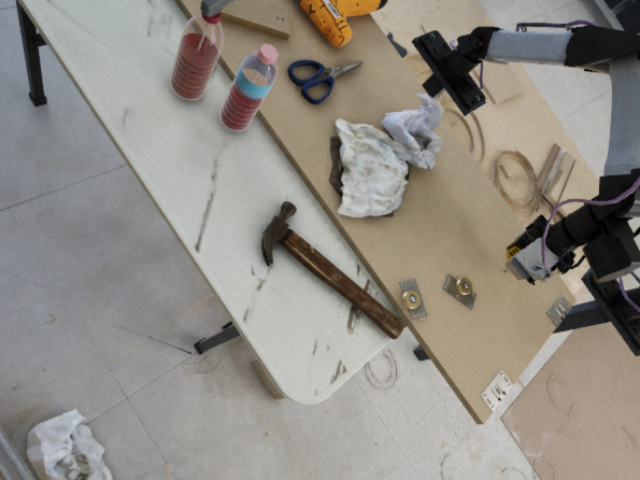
Operator: How much more distant than the point at [509, 367] is the large light wood panel at pixel [532, 129]?
Robot: 59.1 inches
Operator: Depth estimate for the point at [345, 344], please.
Robot: 31.4 inches
Operator: Is the spray bottle at pixel [190, 64] farther from the camera than the dark brown scrap at pixel [337, 158], or is it the other way around?
Robot: the dark brown scrap
Operator: What is the distance between the camera and the red drink bottle at pixel [231, 111]?
Robot: 31.1 inches
Operator: The white rag at pixel [370, 187] — depth?
Robot: 35.0 inches
